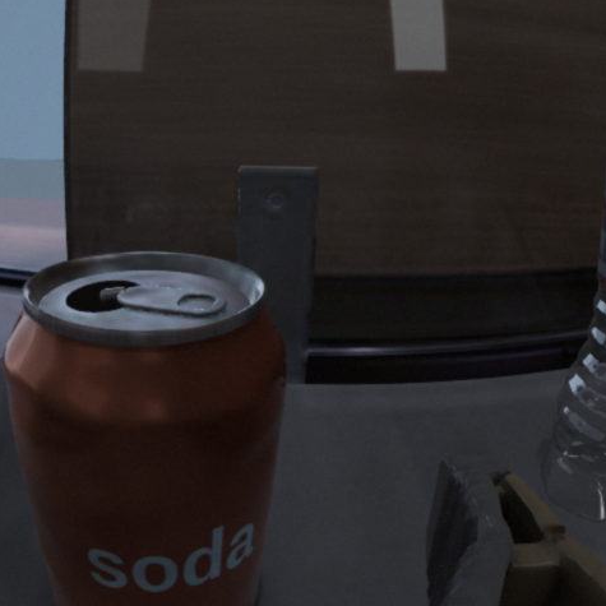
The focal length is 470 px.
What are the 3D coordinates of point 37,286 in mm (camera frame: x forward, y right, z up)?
(95, -59, 2)

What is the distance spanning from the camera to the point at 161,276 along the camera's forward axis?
118 mm

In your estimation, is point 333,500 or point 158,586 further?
point 333,500

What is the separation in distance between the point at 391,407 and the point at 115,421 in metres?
0.226

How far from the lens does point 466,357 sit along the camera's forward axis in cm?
81.9

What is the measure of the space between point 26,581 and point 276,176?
24.8 cm

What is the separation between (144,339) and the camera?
0.076 meters

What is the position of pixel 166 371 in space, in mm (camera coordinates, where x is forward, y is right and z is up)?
(79, -23, -12)

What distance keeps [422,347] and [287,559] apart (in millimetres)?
208

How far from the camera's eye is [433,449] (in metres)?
0.242

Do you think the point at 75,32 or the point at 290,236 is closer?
the point at 290,236

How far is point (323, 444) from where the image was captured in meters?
0.245

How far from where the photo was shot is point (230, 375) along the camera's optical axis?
0.086 meters

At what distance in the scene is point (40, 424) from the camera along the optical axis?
79mm

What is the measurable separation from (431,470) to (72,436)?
19.3 cm

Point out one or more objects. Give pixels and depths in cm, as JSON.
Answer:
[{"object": "red soda can", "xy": [138, 417], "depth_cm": 7.6}]

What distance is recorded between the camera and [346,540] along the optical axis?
18.2cm

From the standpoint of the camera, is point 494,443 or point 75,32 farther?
point 75,32
